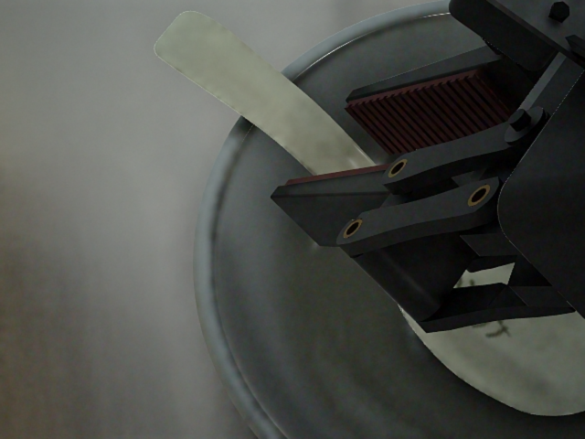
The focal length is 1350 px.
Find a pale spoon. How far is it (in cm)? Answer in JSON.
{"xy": [263, 103], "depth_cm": 40.0}
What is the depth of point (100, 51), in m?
0.492
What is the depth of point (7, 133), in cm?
48.1
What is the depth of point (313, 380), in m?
0.423
